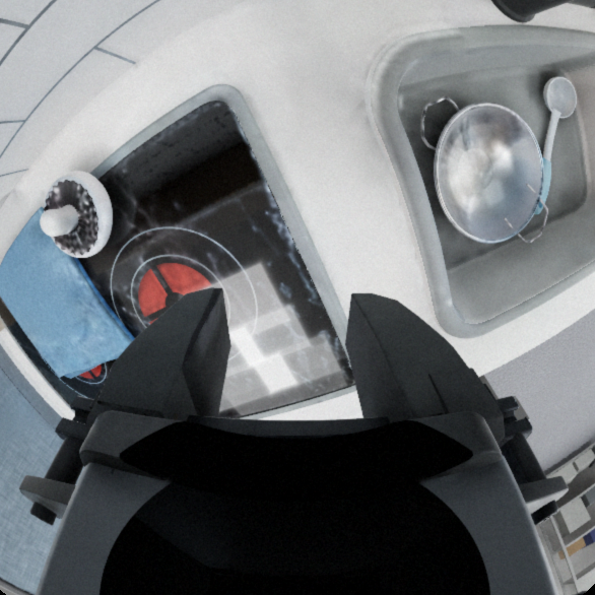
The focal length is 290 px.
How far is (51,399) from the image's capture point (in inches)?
8.61

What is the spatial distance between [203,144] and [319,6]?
89 mm

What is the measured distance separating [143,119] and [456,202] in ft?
0.670

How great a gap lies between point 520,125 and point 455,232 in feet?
0.327

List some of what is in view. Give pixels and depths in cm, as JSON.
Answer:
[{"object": "grey spoon", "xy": [553, 88], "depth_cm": 12.8}, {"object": "silver metal pot", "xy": [497, 194], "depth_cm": 17.8}, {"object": "blue folded cloth", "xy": [45, 296], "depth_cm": 14.4}]

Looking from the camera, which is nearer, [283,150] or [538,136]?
[283,150]

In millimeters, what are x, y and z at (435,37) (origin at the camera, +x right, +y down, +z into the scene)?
(65, -121, 86)

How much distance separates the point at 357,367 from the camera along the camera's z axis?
7.5cm

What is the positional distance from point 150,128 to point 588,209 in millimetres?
357

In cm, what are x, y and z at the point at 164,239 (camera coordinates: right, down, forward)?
(-6.8, -3.0, 13.7)

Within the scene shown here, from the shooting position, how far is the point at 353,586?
0.032 m

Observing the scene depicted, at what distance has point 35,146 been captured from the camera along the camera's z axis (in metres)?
0.099

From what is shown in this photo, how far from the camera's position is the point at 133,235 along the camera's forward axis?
0.135 m

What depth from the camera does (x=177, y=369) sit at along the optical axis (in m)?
0.048

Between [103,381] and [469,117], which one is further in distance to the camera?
[103,381]

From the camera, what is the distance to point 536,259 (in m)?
0.172

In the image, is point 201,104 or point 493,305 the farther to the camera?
point 493,305

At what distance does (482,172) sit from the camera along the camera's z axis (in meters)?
0.174
